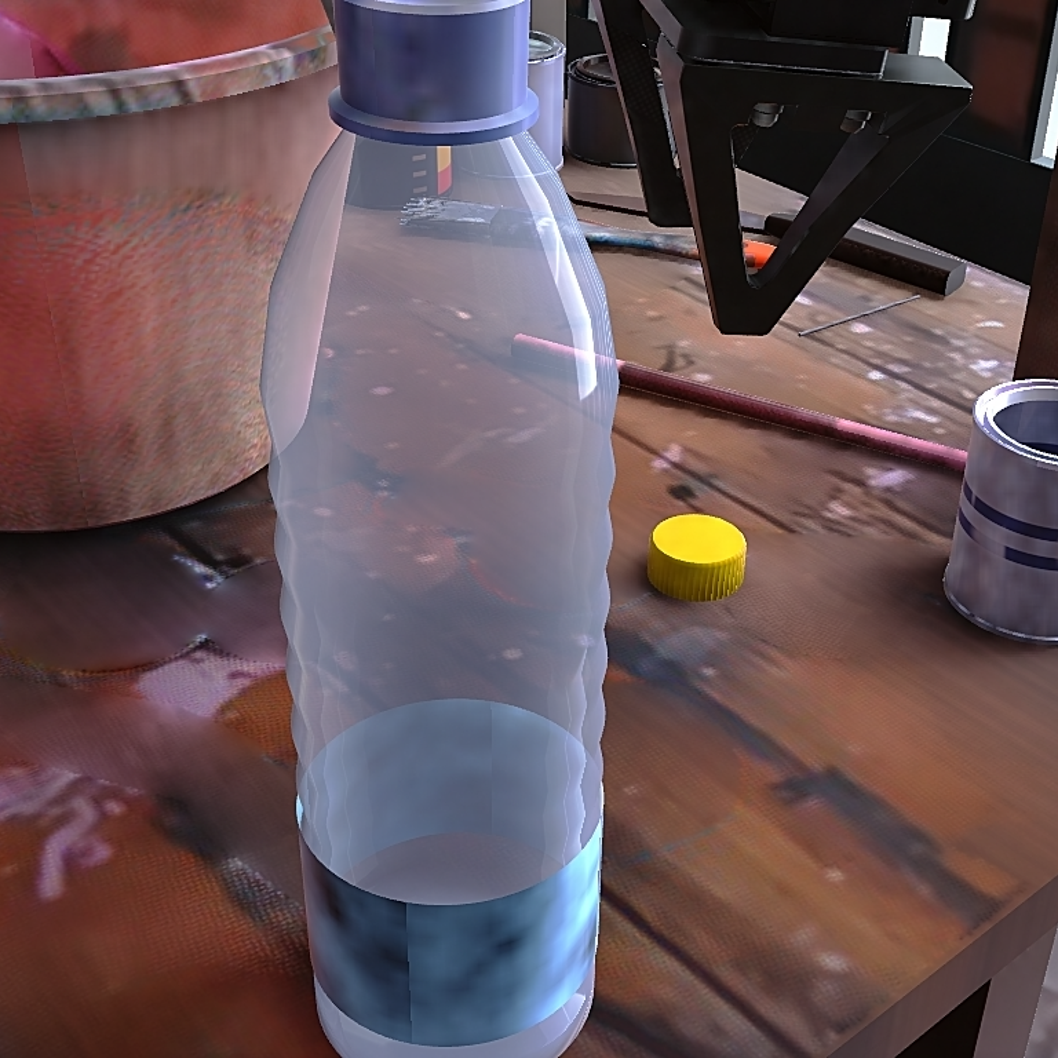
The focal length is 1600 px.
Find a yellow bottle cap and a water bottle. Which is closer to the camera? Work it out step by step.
Yellow bottle cap: pixel (717, 555), depth ≈ 49.9 cm
Water bottle: pixel (411, 340), depth ≈ 24.5 cm
Depths: 24.5 < 49.9
Answer: water bottle
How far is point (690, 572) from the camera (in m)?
0.496
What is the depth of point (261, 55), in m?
0.438
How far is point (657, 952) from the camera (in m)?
0.378
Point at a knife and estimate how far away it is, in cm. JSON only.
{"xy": [861, 248], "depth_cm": 72.8}
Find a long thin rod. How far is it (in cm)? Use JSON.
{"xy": [912, 445], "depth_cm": 58.0}
